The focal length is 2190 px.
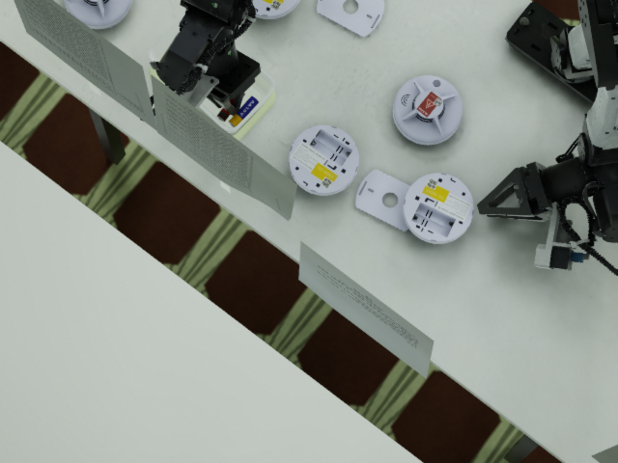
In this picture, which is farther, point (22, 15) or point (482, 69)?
point (482, 69)

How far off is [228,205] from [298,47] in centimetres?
24.8

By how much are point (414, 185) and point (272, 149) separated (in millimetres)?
207

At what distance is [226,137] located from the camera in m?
2.414

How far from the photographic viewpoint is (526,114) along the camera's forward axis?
3.057 m

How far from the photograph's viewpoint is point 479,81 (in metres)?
3.066

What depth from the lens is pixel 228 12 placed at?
280.9cm

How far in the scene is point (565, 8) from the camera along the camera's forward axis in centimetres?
386.6

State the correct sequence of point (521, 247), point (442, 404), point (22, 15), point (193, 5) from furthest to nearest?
point (442, 404)
point (521, 247)
point (193, 5)
point (22, 15)

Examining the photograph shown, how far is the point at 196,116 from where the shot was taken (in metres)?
2.425

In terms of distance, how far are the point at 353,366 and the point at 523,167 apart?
0.876 metres

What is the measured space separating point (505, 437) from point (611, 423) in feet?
2.464

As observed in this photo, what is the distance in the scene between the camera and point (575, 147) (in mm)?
3048

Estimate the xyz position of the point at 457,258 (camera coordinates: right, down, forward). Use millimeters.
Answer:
(204, 37, 3016)

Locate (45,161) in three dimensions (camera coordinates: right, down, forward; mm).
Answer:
(-457, -122, 3802)

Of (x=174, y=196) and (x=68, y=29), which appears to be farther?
(x=174, y=196)

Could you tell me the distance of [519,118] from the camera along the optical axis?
3056 millimetres
